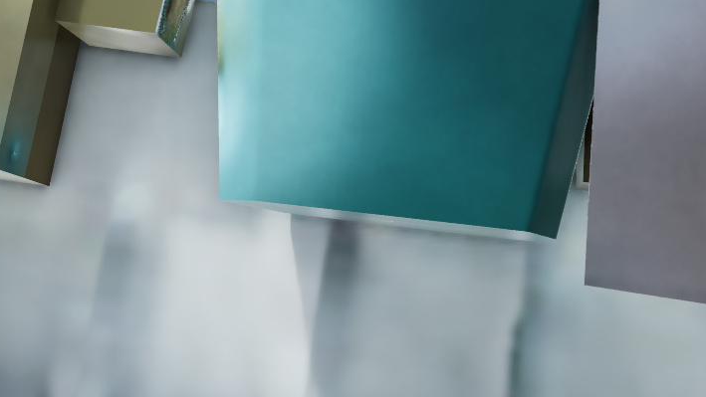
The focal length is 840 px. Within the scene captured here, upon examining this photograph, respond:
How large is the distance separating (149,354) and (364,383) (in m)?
0.177

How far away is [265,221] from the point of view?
27.29 inches

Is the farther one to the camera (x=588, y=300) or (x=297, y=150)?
(x=588, y=300)

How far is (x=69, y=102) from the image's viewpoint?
0.734 metres

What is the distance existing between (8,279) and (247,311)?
0.679ft

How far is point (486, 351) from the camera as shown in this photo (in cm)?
65.2

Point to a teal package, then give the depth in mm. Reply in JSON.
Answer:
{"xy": [417, 130], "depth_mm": 594}

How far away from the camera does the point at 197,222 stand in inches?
27.61

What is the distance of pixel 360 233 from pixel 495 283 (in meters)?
0.114

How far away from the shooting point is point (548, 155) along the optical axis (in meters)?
0.579

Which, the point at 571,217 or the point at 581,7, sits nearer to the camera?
the point at 581,7

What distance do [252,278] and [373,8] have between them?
238 millimetres

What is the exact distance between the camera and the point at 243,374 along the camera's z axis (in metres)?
0.677

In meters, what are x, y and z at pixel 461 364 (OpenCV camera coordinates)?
(0.085, 0.130, 0.654)

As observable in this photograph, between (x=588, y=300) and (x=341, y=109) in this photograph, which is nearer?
(x=341, y=109)

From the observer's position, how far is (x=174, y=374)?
685mm

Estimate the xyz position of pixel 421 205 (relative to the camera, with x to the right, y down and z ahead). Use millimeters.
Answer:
(48, 5, 587)

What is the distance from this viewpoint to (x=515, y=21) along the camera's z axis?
1.941 feet
